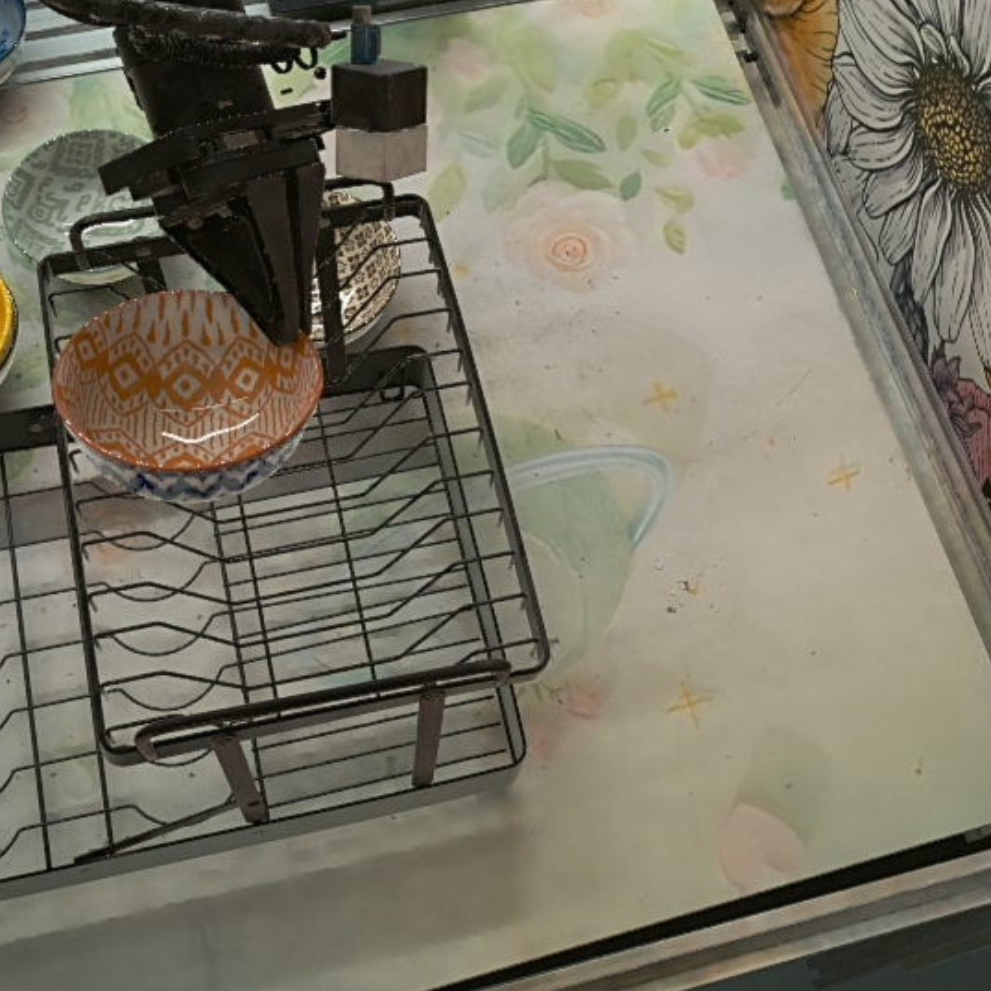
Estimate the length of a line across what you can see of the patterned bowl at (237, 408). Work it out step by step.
True size: about 11.7 cm
Edges: (70, 337), (295, 450)
Apparent size = sqrt((295 - 70)^2 + (450 - 337)^2) = 252 px
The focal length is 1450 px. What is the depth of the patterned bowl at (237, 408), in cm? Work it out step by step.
Distance from the camera = focal length * true size / apparent size = 1450 * 11.7 / 252 = 67.3 cm
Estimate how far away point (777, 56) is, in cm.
122.3
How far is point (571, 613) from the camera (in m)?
0.936
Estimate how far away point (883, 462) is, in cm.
99.7
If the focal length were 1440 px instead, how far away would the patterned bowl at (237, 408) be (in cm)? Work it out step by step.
Distance from the camera = focal length * true size / apparent size = 1440 * 11.7 / 252 = 66.9 cm
